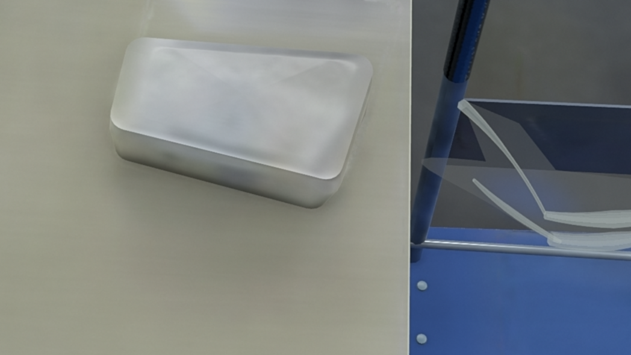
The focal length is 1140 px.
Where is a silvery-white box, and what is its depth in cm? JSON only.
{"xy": [164, 85], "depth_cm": 92.7}
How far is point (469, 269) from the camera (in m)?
1.554
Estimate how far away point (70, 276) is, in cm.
89.7
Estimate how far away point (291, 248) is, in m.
0.932
